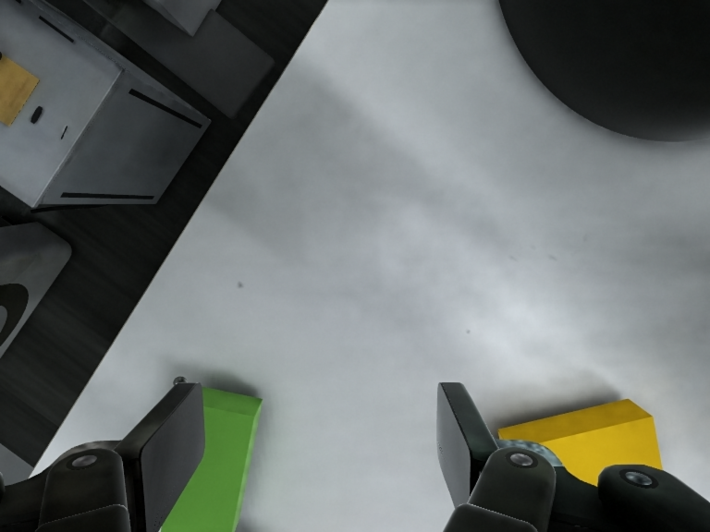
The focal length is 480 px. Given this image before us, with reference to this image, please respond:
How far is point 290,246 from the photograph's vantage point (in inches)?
8.80

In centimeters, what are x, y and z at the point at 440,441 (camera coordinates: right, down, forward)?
(2.3, 4.7, 12.7)

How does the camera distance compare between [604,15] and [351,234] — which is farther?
[351,234]

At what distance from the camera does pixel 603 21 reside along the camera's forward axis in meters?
0.169

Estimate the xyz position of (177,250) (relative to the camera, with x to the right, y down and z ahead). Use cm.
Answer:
(-8.3, -0.7, 22.4)

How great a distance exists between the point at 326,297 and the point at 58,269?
101.8 centimetres

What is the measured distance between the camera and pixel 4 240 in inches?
34.45

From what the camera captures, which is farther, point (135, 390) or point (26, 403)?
point (26, 403)

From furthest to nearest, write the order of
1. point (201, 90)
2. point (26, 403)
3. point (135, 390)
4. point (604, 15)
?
1. point (26, 403)
2. point (201, 90)
3. point (135, 390)
4. point (604, 15)

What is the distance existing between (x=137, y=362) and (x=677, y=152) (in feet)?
0.891

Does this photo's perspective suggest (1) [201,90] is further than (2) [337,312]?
Yes

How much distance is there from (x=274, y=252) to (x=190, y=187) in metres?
0.907

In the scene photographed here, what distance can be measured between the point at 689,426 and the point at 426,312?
0.469 feet

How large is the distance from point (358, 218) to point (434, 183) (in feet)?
0.127

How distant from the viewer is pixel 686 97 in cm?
17.8

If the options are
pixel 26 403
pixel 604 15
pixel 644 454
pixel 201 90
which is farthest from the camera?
pixel 26 403

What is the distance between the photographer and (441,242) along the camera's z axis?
8.79 inches

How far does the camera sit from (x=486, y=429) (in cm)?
10.4

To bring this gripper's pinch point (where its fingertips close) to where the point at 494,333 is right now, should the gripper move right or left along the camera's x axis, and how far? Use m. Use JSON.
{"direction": "right", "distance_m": 0.076}

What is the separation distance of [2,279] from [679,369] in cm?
98.3

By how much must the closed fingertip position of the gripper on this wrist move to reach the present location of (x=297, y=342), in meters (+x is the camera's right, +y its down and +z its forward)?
(-0.018, -0.005, 0.090)

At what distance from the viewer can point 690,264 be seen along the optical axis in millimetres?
225

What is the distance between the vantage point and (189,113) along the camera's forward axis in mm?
891

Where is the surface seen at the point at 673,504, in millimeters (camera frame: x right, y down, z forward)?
(50, 37, 75)

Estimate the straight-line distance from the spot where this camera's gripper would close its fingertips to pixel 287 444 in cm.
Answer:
11.1

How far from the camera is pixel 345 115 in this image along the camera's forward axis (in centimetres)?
21.5

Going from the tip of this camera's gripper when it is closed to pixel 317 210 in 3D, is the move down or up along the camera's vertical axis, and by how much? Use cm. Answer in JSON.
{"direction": "up", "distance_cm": 6.8}
